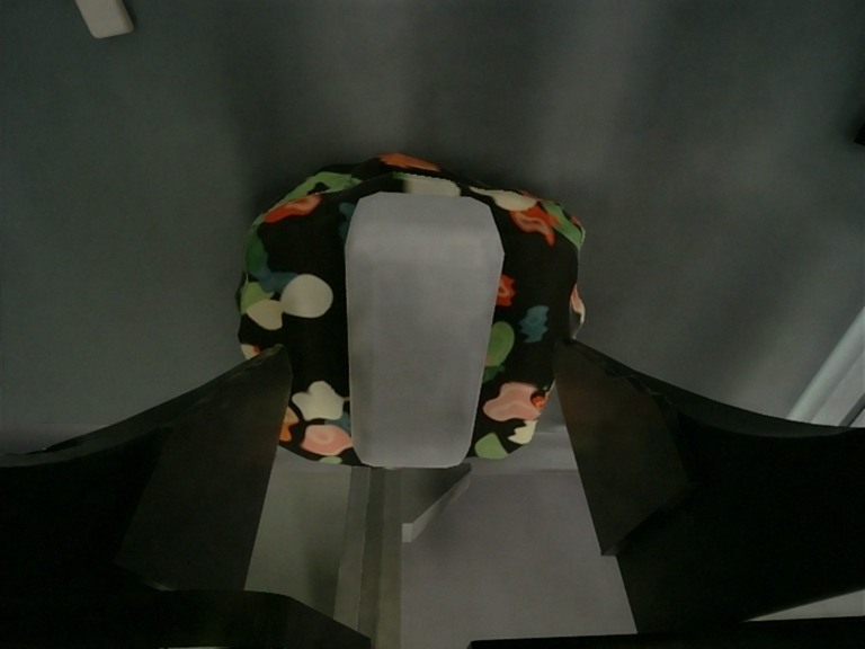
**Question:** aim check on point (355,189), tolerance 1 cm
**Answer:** no

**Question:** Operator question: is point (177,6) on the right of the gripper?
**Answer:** no

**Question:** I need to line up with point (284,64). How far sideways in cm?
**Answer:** left by 4

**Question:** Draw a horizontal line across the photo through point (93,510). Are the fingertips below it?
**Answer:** no

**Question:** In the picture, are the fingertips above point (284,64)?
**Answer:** no

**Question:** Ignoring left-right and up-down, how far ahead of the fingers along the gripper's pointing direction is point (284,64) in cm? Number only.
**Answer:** 8

